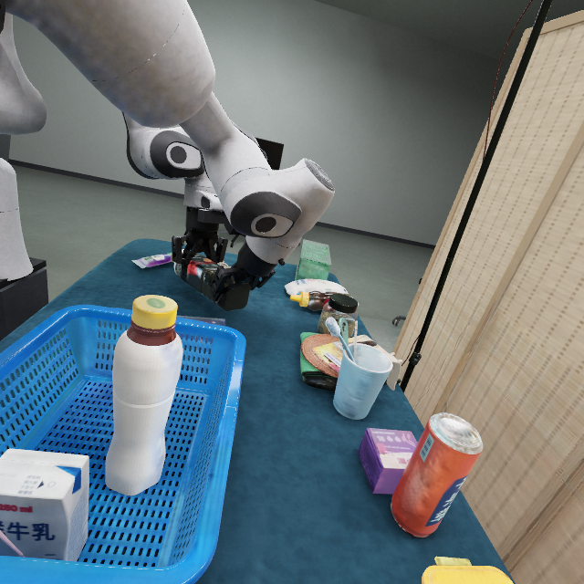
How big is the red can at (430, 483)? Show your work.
Actual size ≈ 15.2 cm
Endpoints: (406, 533), (463, 419)
Size in the image = √((463 − 406)² + (533 − 419)²) = 127 px
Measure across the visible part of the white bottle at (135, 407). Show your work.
Actual size ≈ 5.4 cm
Endpoints: (113, 405), (169, 411)
Size in the image = √((169 − 113)² + (411 − 405)²) = 56 px
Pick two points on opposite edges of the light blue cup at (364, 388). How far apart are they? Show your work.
Actual size ≈ 12.1 cm
Endpoints: (357, 419), (375, 347)
Size in the image = √((375 − 357)² + (419 − 347)²) = 74 px
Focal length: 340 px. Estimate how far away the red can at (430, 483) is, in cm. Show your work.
Depth = focal length × actual size ÷ size in the image = 340 × 15.2 ÷ 127 = 40.7 cm
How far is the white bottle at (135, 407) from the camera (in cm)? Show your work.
Depth = focal length × actual size ÷ size in the image = 340 × 5.4 ÷ 56 = 32.8 cm
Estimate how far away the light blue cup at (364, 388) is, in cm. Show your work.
Depth = focal length × actual size ÷ size in the image = 340 × 12.1 ÷ 74 = 55.6 cm
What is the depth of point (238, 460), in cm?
43.9
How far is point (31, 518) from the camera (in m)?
0.256
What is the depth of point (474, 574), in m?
0.299
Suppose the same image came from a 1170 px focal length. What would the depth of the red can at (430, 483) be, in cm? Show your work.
Depth = focal length × actual size ÷ size in the image = 1170 × 15.2 ÷ 127 = 140.0 cm
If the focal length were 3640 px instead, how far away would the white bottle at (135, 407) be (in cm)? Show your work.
Depth = focal length × actual size ÷ size in the image = 3640 × 5.4 ÷ 56 = 351.0 cm
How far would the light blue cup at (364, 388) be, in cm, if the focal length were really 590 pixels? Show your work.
Depth = focal length × actual size ÷ size in the image = 590 × 12.1 ÷ 74 = 96.5 cm
